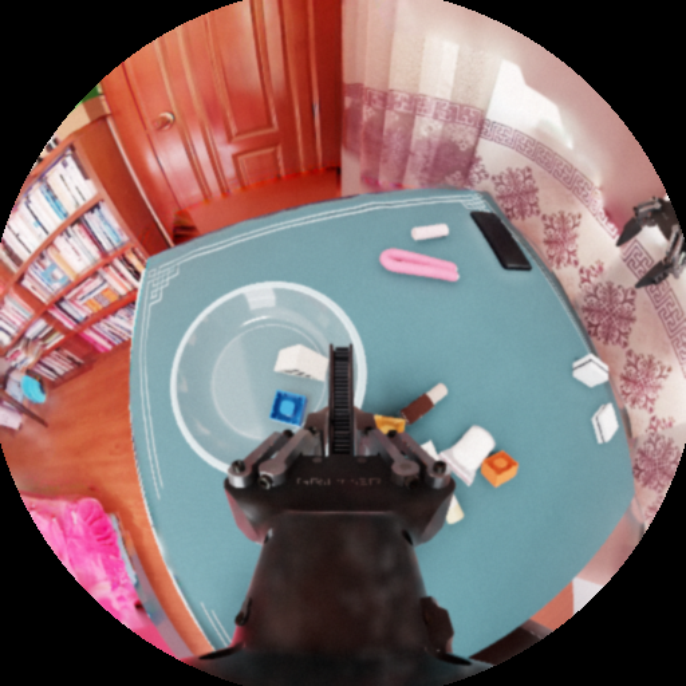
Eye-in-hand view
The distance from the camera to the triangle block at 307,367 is 0.265 metres.
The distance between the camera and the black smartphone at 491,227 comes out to 0.401 metres.
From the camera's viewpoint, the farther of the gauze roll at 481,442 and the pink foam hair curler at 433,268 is the pink foam hair curler.
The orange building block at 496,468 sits 0.213 metres from the camera.
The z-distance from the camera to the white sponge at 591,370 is 0.242 metres.
